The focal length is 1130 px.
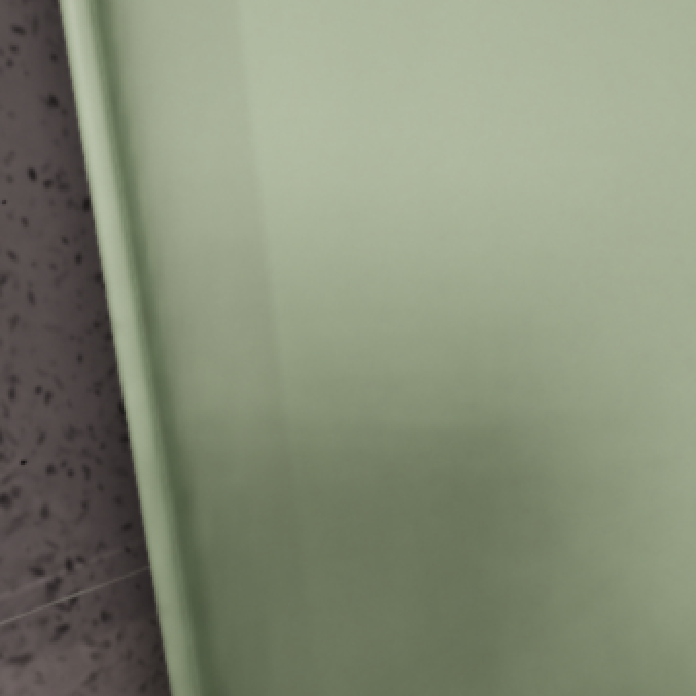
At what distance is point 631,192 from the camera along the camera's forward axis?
229 millimetres

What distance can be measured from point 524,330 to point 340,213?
0.05 m

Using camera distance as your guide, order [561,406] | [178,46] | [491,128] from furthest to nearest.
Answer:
[561,406] > [491,128] > [178,46]

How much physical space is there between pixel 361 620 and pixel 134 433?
0.07 metres

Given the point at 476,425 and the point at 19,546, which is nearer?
the point at 19,546

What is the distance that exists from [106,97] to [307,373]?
0.06 meters

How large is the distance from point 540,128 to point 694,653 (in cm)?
13.0

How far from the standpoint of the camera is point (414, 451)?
0.737 ft

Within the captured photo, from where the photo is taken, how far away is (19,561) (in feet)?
0.67

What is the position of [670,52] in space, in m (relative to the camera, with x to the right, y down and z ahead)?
(0.063, -0.057, 0.225)

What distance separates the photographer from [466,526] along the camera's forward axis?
0.23 metres

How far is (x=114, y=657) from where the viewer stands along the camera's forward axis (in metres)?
0.21

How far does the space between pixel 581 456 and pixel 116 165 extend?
11.6cm

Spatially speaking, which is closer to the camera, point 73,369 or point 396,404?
point 73,369

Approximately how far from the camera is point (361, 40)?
0.20 m

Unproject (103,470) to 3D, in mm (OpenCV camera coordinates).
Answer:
(-45, 22, 205)

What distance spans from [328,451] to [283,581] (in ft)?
0.09

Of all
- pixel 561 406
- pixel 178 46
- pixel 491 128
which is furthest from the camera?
pixel 561 406

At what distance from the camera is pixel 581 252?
228mm

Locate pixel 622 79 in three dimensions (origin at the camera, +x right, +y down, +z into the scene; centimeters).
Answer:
(5.3, -5.2, 22.3)

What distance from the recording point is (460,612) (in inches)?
9.35

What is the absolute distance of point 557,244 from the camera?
22.6 centimetres
